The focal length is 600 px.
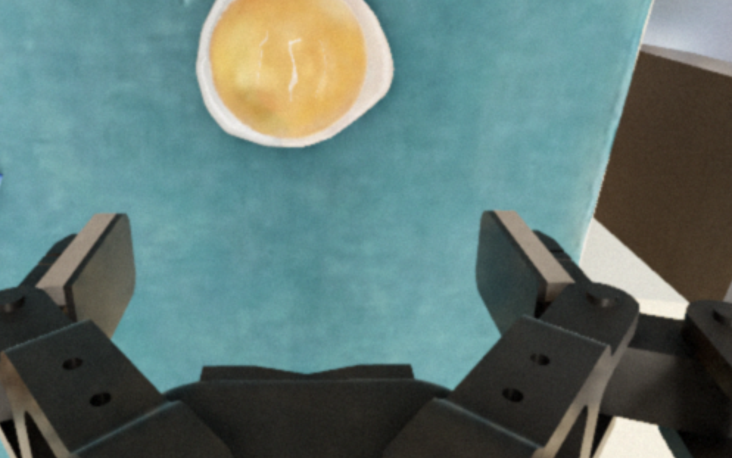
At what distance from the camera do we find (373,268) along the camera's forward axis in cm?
35.1

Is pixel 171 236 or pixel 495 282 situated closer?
pixel 495 282

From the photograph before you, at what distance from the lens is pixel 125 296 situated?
14.0 centimetres

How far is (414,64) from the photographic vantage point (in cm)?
30.3

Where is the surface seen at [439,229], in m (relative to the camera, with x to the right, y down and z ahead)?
(0.040, -0.001, 0.345)

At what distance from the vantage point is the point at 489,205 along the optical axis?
34.2 centimetres

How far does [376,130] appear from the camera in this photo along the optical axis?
316mm

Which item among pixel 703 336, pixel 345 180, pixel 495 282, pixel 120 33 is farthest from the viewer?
pixel 345 180

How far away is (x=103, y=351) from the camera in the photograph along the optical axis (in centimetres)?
8.0

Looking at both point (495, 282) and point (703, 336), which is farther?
point (495, 282)

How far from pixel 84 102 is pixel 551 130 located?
0.244 meters

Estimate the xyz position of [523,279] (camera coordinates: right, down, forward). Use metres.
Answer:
(0.030, 0.009, 0.123)

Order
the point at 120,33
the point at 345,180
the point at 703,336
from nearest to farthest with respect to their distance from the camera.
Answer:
1. the point at 703,336
2. the point at 120,33
3. the point at 345,180

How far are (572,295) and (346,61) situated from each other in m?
0.179

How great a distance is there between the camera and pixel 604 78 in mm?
317

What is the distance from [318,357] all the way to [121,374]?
303mm

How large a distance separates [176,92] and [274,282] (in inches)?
4.78

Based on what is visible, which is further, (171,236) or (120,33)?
(171,236)

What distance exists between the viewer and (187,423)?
0.216ft

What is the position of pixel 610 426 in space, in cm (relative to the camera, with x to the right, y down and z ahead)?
(4.1, 3.3, 11.1)

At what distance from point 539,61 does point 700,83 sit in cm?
18.0

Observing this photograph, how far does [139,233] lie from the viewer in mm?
326

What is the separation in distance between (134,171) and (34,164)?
53mm
